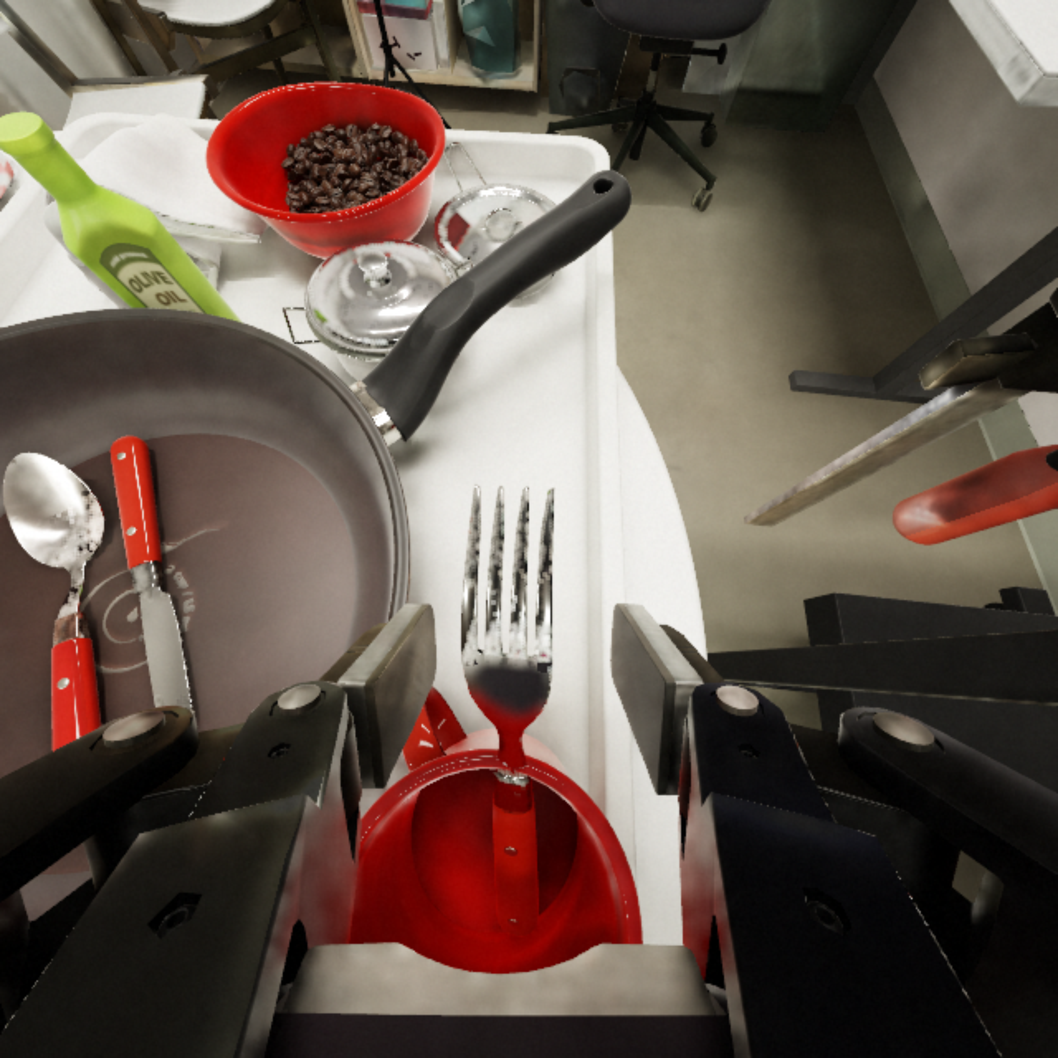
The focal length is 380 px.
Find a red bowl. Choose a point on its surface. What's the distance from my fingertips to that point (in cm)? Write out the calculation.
Where the fingertips would meet: at (522, 637), depth ≈ 10.3 cm
Red bowl: at (250, 184), depth ≈ 27.9 cm
Ahead = object depth - fingertip depth = 27.9 - 10.3 = 17.6 cm
Right of the fingertips ≈ -20.4 cm
Down from the fingertips ≈ -28.4 cm
Distance = √(ahead² + right² + down²) = √(17.6² + (-20.4)² + (-28.4)²) = 39.1 cm
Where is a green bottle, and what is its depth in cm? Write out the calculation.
Pixel: (134, 252)
Edges: (81, 262), (137, 202)
Size in the image = √((137 - 81)² + (262 - 202)²) = 82 px
Physical size ≈ 4.1 cm
Depth = focal length × physical size / size in the image = 380 × 4.1 / 82 = 19.0 cm
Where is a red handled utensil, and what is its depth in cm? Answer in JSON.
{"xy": [57, 531], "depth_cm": 21.2}
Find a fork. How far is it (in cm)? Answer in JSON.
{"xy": [528, 683], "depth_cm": 9.9}
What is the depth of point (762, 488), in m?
1.066
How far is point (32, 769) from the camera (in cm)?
4.3
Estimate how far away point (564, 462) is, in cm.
24.4
